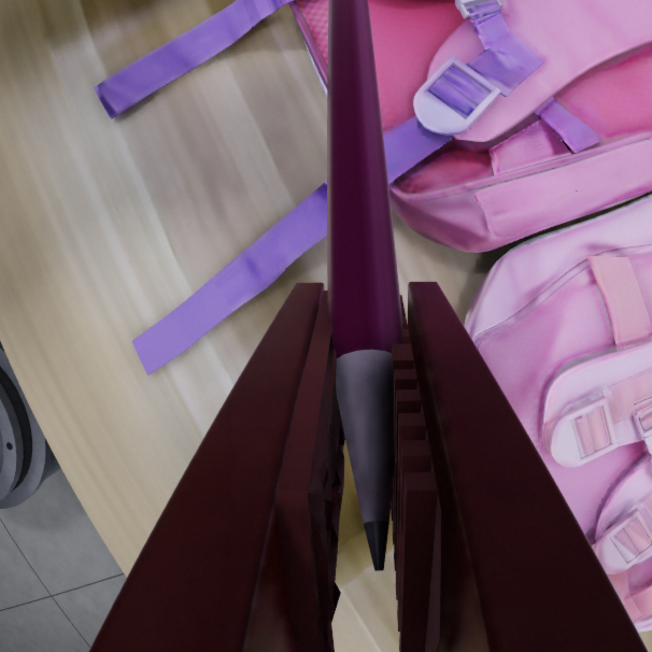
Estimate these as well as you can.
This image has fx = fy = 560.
Q: How far in front of the tool tip does the purple backpack strap at pixel (x=301, y=238) sit along the gripper's pointing direction, ignoring sideways offset, in cm? A rough figure will do. Answer in a sentence.
A: Measured along the approach axis, the fingertips are short of the purple backpack strap at pixel (x=301, y=238) by 23 cm.
Q: Need the left-right offset of the purple backpack strap at pixel (x=301, y=238) wrt the fingertips. I need it in cm. A rough figure will do. Answer in a sentence.
A: The sideways correction needed to align the end effector with the purple backpack strap at pixel (x=301, y=238) is 4 cm to the left.
